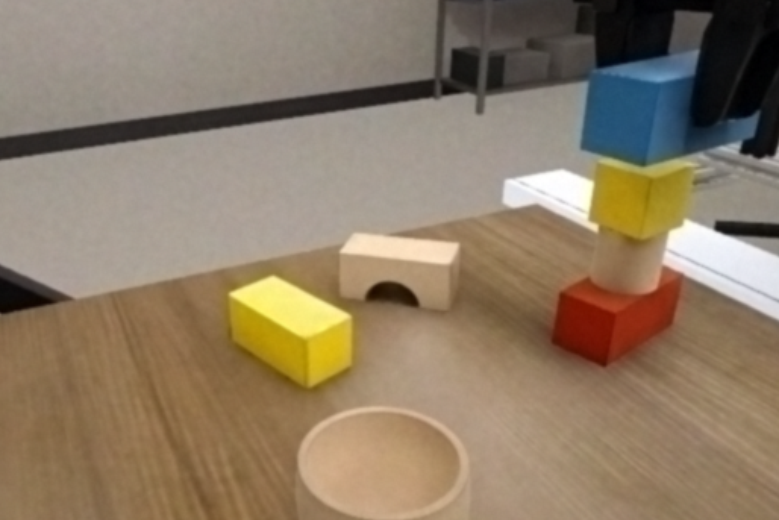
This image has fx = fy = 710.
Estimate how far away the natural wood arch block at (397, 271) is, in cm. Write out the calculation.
Physical size ≈ 6.4 cm
Endpoints: (339, 266), (457, 277)
Size in the image = √((457 − 339)² + (277 − 266)²) = 119 px
Distance from the camera = focal length × physical size ÷ size in the image = 710 × 6.4 ÷ 119 = 38.2 cm
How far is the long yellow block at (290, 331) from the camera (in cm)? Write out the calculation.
Physical size ≈ 6.9 cm
Endpoints: (229, 300), (351, 363)
Size in the image = √((351 − 229)² + (363 − 300)²) = 137 px
Distance from the camera = focal length × physical size ÷ size in the image = 710 × 6.9 ÷ 137 = 35.8 cm
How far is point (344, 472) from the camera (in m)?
0.22
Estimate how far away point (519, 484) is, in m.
0.27
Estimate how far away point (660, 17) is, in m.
0.27
